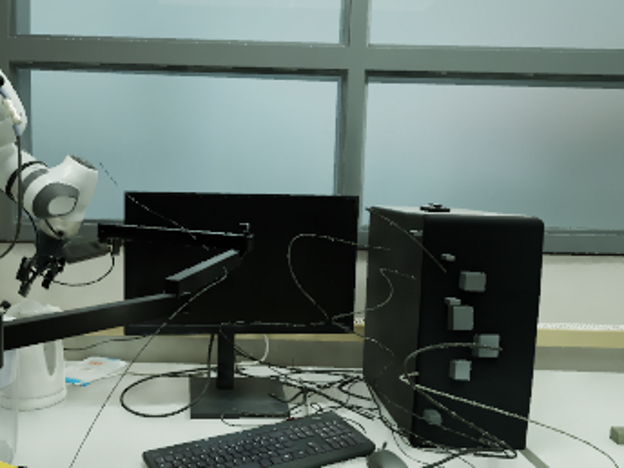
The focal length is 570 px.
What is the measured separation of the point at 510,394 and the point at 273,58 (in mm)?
1041

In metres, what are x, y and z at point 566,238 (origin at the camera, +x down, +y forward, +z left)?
(0.014, 1.801, -0.732)

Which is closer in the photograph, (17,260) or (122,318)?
(122,318)

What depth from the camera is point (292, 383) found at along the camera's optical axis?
156.8 cm

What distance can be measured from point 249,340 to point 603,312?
41.99 inches

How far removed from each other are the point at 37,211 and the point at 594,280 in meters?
1.58

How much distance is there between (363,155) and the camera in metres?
1.71

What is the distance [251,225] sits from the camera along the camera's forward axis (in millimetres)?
1339

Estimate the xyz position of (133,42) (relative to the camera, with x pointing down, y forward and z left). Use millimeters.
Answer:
(-537, 1552, 504)

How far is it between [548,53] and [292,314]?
1.06 meters

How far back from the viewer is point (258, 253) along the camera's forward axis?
4.428 ft

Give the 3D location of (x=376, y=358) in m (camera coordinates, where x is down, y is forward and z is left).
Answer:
(0.323, 1.522, -0.159)

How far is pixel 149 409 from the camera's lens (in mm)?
1321

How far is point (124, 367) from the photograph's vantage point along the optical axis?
62.59 inches

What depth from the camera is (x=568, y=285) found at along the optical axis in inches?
72.24

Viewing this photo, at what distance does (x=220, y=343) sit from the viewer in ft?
4.70

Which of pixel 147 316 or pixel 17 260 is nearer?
pixel 147 316

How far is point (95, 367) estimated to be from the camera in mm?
1549

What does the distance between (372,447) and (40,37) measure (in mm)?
1373

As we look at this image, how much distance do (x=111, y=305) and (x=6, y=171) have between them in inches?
26.84
